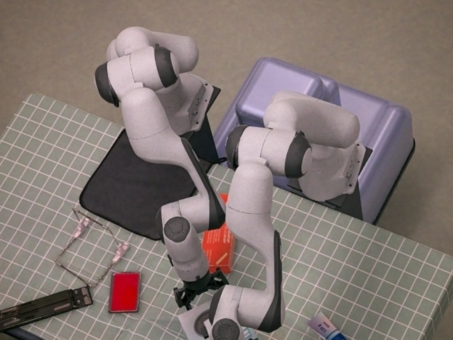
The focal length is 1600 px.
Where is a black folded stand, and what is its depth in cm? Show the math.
Position in the image: (51, 304)
Endpoints: (40, 297), (47, 318)
Span in the image = sqrt((47 - 40)**2 + (318 - 297)**2) = 22 px
Real span ~ 6.3 cm
Depth = focal length * real span / span in the image = 1600 * 6.3 / 22 = 458.2 cm
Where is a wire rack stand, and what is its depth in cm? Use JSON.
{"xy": [120, 251], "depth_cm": 447.9}
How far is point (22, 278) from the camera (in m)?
4.50
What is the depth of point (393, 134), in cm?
497.6
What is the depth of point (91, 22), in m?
5.81
